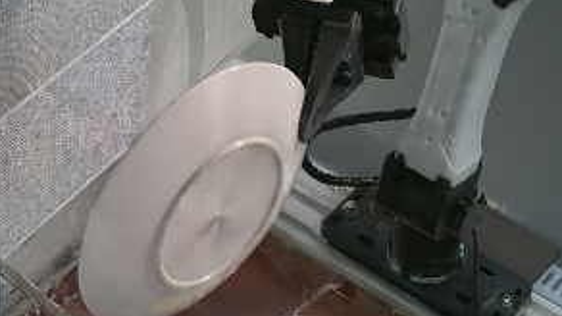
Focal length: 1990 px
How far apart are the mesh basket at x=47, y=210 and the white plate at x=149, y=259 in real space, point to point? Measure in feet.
1.4
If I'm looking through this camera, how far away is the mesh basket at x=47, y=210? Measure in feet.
5.4
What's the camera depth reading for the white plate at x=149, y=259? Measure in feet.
4.1
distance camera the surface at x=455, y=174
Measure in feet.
5.7
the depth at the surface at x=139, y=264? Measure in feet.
4.1
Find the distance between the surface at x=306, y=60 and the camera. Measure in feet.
4.3
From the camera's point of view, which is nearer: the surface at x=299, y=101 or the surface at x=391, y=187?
surface at x=299, y=101
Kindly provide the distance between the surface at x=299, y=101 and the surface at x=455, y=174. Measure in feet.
1.5
